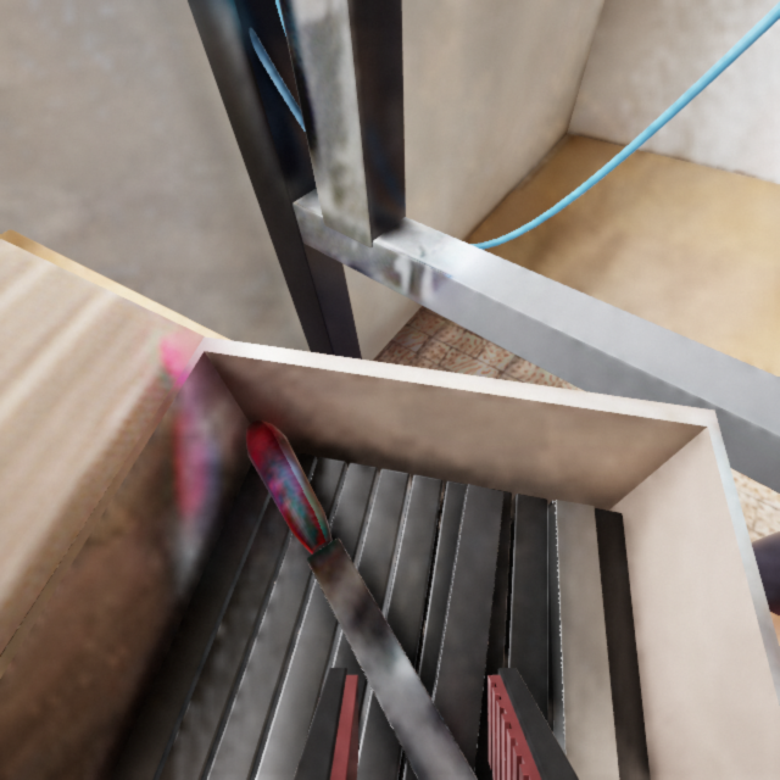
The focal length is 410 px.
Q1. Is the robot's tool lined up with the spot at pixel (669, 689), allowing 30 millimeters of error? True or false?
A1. False.

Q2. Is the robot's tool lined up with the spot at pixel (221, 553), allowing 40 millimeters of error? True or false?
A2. False.

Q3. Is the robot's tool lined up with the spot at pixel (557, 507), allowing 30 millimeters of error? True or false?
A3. False.

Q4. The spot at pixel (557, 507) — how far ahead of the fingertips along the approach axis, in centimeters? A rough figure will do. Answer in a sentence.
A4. The axial distance from the jaws to the spot at pixel (557, 507) is 5 centimeters.

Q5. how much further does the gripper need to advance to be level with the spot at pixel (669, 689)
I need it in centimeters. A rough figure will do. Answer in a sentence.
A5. The approach depth from the fingertips to the spot at pixel (669, 689) is about 1 centimeter.

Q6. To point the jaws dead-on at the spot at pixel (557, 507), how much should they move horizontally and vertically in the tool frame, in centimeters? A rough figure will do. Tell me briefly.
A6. Move 5 centimeters right and 4 centimeters up.

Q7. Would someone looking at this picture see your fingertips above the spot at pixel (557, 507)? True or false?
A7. False.

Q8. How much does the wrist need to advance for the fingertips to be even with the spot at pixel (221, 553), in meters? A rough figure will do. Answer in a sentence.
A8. Ignoring sideways offset, the spot at pixel (221, 553) is ahead of the fingertips along the gripper's pointing direction by 0.05 meters.

